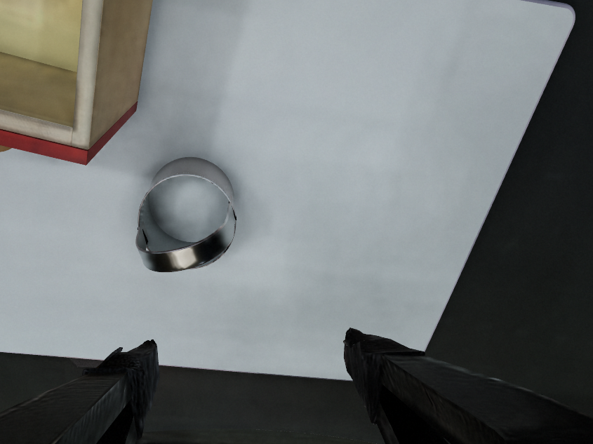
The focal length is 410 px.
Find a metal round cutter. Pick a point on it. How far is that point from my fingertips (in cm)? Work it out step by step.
Where the fingertips would meet: pixel (251, 344), depth ≈ 14.4 cm
Metal round cutter: pixel (188, 254), depth ≈ 19.4 cm
Forward = object depth − fingertip depth = 19.4 − 14.4 = 5.0 cm
Right of the fingertips ≈ -2.9 cm
Down from the fingertips ≈ -3.0 cm
Straight-line distance = √(forward² + right² + down²) = √(5.0² + (-2.9)² + (-3.0)²) = 6.5 cm
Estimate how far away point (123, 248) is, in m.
0.274
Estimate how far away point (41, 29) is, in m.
0.209
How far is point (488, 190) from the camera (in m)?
0.267
